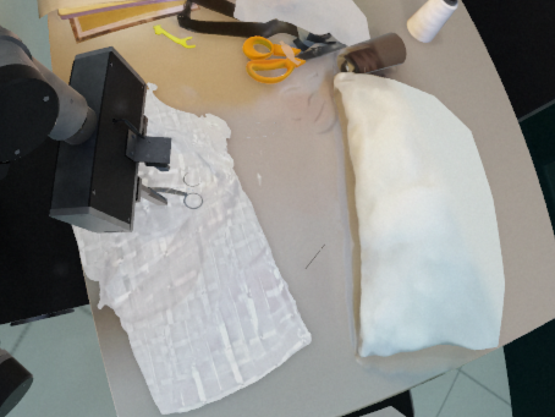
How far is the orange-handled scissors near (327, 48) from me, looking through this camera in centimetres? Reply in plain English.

The orange-handled scissors near (327, 48) sits about 67.5 cm away.

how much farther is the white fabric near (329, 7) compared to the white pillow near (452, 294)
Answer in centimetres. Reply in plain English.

By about 10.7 cm.

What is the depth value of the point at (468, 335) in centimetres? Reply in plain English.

Looks like 56.9 cm.

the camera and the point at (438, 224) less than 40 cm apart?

No.

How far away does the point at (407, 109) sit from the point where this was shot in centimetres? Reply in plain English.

Roughly 60.3 cm from the viewpoint.

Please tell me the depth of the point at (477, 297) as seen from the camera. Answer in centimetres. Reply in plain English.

Estimated at 57.3 cm.

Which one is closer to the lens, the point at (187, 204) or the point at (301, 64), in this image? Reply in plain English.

The point at (187, 204), I think.

